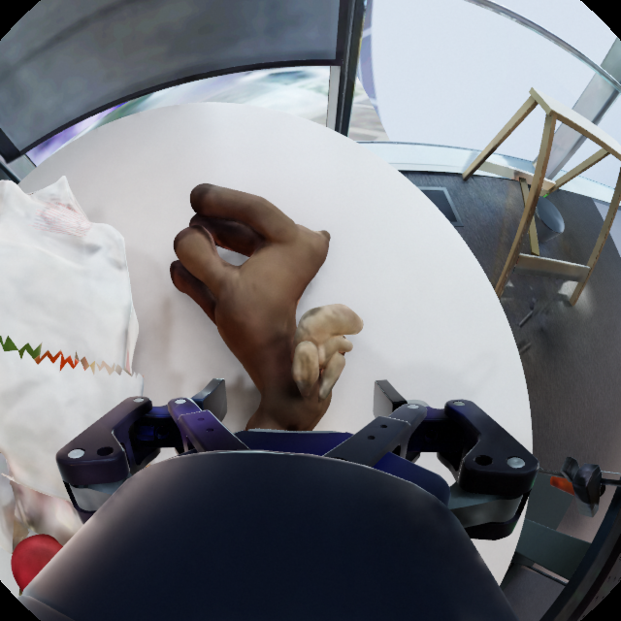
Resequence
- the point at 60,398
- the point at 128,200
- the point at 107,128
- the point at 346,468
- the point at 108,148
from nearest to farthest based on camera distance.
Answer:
the point at 346,468 → the point at 60,398 → the point at 128,200 → the point at 108,148 → the point at 107,128

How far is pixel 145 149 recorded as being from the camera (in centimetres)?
29.5

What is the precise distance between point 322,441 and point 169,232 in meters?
0.250

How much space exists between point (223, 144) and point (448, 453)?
364 mm

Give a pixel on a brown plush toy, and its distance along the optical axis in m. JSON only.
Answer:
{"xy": [254, 225], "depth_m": 0.193}

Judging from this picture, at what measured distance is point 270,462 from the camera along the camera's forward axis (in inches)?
1.25

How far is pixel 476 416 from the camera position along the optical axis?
0.286 ft

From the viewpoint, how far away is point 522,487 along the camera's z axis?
49 mm

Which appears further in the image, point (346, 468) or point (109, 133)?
point (109, 133)

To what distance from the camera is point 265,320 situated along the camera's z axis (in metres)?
0.170

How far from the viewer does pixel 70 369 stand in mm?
106

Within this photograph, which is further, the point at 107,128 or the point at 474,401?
the point at 107,128

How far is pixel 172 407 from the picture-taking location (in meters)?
0.101

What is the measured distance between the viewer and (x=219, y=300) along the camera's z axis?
0.177m

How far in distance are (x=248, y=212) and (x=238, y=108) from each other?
256 mm

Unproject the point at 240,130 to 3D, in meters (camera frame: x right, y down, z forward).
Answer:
(-0.089, -0.227, 0.301)

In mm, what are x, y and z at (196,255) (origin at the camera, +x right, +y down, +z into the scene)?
(-79, -38, 183)

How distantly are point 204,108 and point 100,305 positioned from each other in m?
0.349
